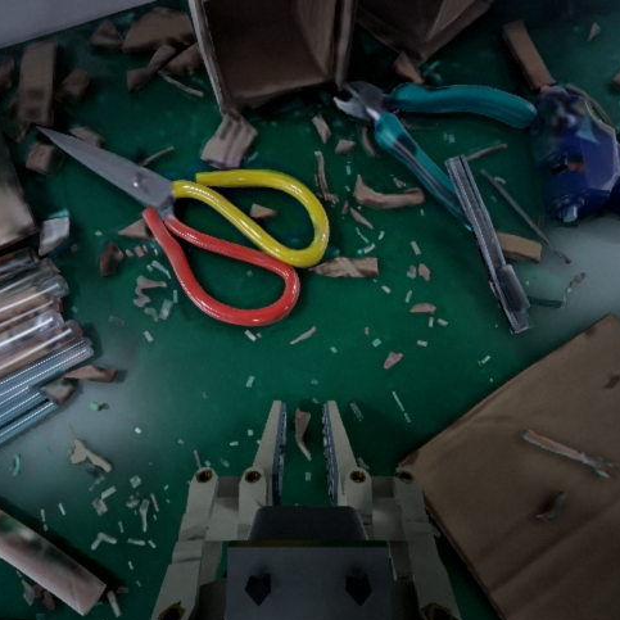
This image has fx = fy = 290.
- forward distance from the gripper tips along the gripper's axis to the blue hot glue gun at pixel (x=556, y=144): 0.093 metres.
- fingertips to the teal pliers at pixel (x=479, y=98): 0.278 metres.
- left or right from the gripper to the cardboard offcut at pixel (x=175, y=67): Left.
- the spot at pixel (x=34, y=303) alignment move from the tool axis: Left 0.183 metres, then up 0.060 metres.
- the spot at pixel (x=45, y=105) distance (gripper tips): 0.316 metres.
- end effector lateral offset to the blue hot glue gun at pixel (x=556, y=144): Right 0.184 metres.
- tool-frame planar fingertip move to the cardboard scrap at pixel (x=301, y=428): Left 0.002 metres, then down 0.013 metres.
- hand-frame displacement to the spot at pixel (x=466, y=173): Right 0.112 metres, then up 0.145 metres, then forward 0.074 metres.
